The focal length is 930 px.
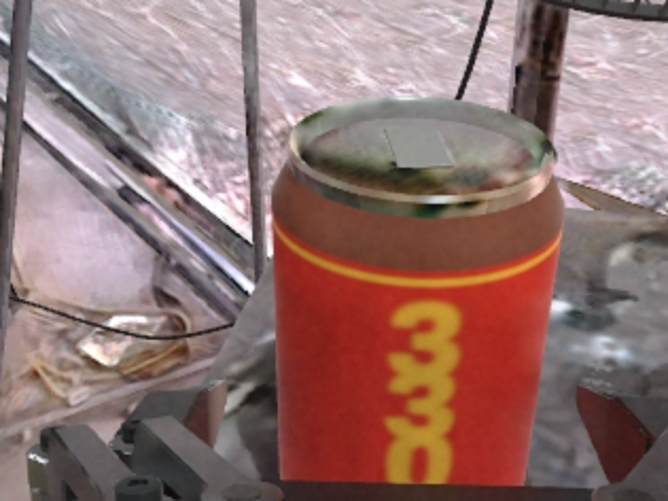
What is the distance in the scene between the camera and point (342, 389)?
0.200 m

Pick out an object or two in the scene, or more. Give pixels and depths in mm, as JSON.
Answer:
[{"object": "red can", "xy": [437, 270], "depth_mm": 181}]

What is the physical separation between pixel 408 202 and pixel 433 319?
0.025 meters

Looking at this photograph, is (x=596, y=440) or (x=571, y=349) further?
(x=571, y=349)

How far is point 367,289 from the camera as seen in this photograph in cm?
18.5

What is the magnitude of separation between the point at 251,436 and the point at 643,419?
0.424 feet

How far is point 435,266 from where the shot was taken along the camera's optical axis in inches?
7.09

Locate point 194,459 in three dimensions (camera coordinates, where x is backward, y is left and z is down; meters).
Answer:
(-0.134, 0.020, 0.030)

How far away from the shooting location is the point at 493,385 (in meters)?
0.199

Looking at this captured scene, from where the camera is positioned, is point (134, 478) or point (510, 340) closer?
point (134, 478)

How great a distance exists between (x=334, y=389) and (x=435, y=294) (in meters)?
0.035

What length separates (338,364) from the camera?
0.647 feet

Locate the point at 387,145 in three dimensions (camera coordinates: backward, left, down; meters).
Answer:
(-0.211, -0.012, -0.024)

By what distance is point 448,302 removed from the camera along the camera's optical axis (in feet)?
0.604

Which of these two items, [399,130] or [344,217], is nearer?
[344,217]

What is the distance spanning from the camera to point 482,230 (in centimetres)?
18.1

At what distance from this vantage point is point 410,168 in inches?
7.80
